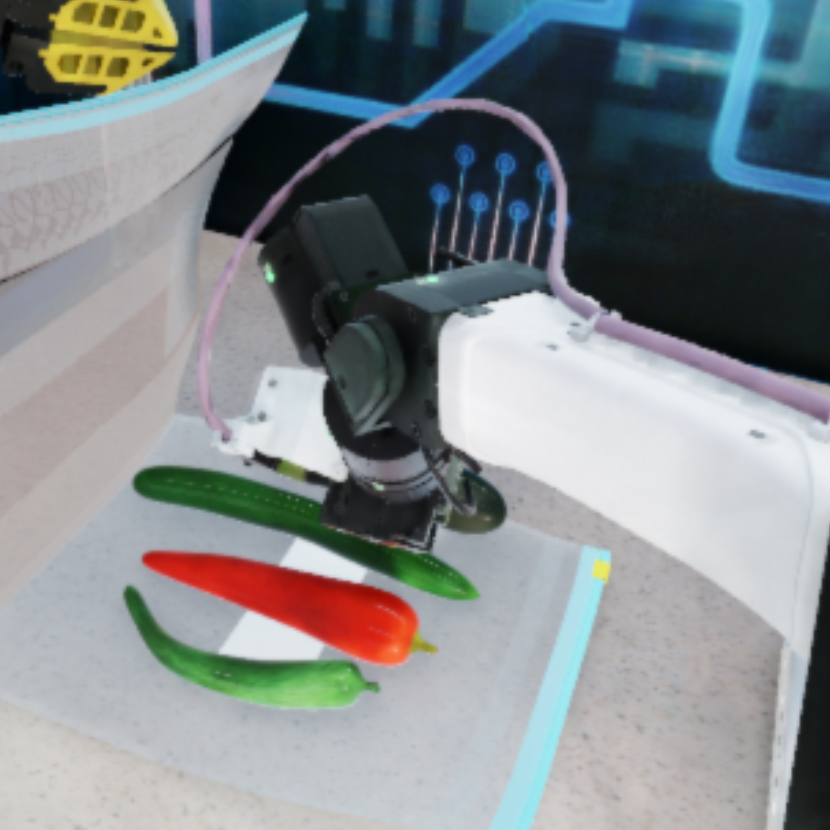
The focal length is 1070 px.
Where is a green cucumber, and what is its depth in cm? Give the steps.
Pixel: (239, 494)
Edges: (142, 470), (468, 579)
Apparent size = √((468 - 142)² + (579 - 470)²) = 344 px
Actual size ≈ 21.9 cm
Distance from the camera = focal length × actual size / apparent size = 1070 × 21.9 / 344 = 68.1 cm
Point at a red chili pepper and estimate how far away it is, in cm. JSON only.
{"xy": [310, 598], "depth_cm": 61.0}
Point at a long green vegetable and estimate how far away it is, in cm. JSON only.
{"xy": [247, 677], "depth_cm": 57.0}
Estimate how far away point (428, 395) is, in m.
0.409
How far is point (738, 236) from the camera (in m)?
0.866
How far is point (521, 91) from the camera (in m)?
0.881
